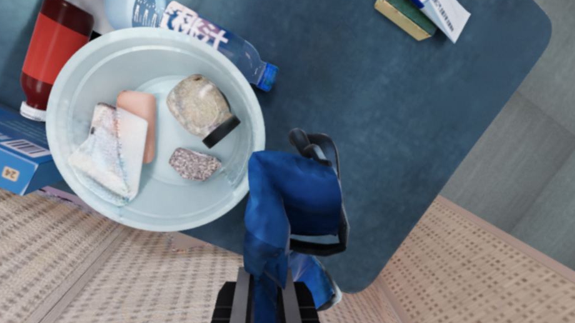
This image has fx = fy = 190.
### The gripper needs to line up with the mottled beige jar; what side-to-side move does that take? I need it in meters. Roughly is fine.
left: 0.08

### Along the direction of approach, how far does the mottled beige jar lie ahead of the tips? I need it in meters. Roughly is fine.
0.20

### For alignment with the mottled beige jar, how much vertical motion in the tool frame does the gripper need? I need it in meters. Roughly is fine.
up: 0.07

